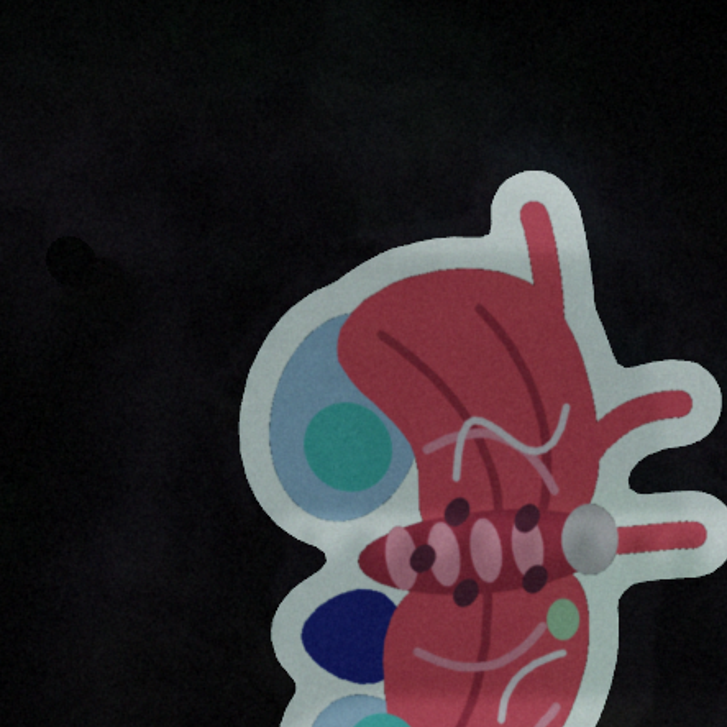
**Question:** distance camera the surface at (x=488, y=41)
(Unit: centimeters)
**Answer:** 10.9

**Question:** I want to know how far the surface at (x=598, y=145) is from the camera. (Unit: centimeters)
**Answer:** 10.8

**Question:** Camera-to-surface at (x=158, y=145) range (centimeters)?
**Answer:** 11.0

